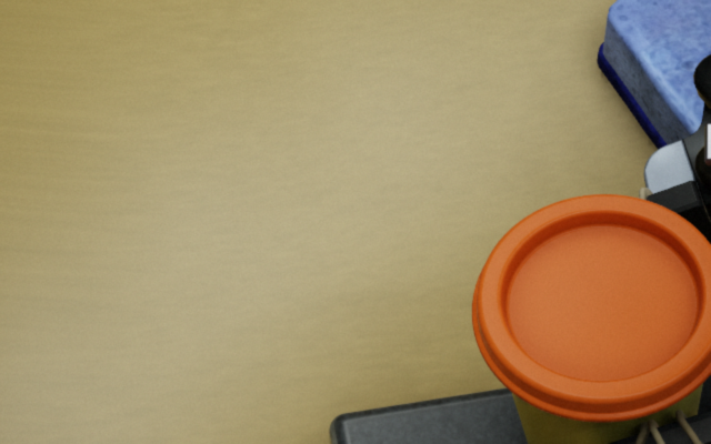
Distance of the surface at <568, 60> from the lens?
0.550 m
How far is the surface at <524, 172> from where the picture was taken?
0.526 m
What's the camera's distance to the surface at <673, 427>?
0.382 m
